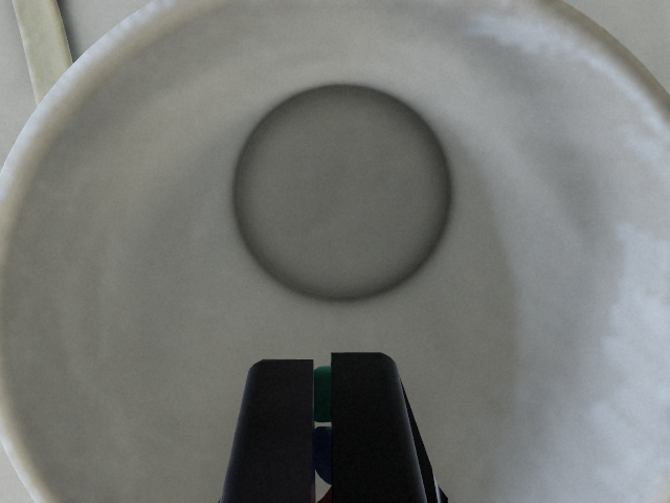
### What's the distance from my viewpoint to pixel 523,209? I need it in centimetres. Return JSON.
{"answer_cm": 13.0}

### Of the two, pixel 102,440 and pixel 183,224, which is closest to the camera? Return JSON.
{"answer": "pixel 102,440"}

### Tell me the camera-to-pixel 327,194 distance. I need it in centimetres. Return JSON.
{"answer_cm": 18.0}

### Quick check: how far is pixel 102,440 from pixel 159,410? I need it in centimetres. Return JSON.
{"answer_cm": 1.6}

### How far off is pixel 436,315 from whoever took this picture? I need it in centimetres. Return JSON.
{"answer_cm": 16.0}

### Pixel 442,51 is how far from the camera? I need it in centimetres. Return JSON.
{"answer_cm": 10.0}

